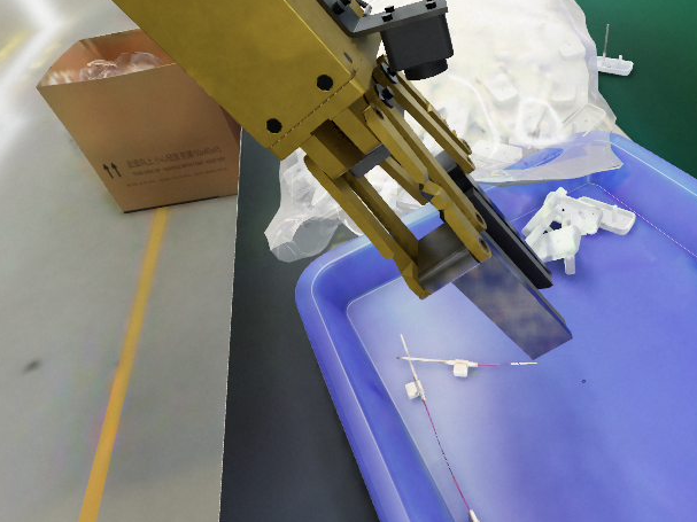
Question: Estimate how far from the lens the point at column 542, row 467 is.
(A) 0.137 m
(B) 0.277 m
Answer: (B)

Question: What is the depth value of the point at column 157, row 104?
(A) 1.637 m
(B) 2.310 m
Answer: (A)

Question: For this image, determine the depth of the point at column 635, row 178.
(A) 0.174 m
(B) 0.251 m
(C) 0.362 m
(D) 0.121 m
Answer: (C)

